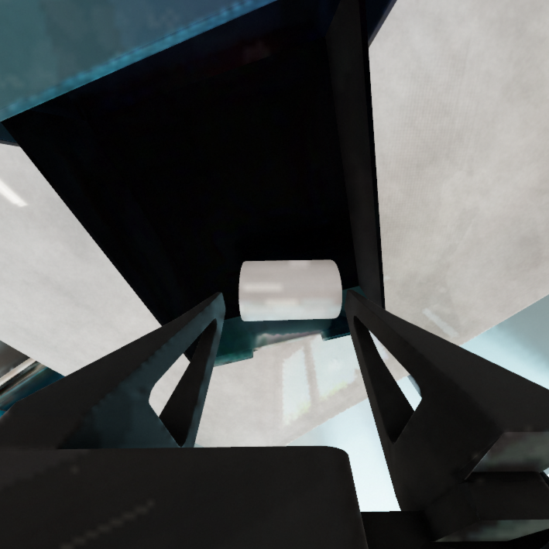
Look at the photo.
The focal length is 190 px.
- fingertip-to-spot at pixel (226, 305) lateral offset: 5 cm to the left
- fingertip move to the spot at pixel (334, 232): 3 cm to the right, 3 cm up, 3 cm forward
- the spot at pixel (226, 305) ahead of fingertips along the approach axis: 3 cm
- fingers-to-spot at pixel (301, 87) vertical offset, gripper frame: 11 cm up
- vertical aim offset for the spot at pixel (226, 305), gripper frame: 3 cm down
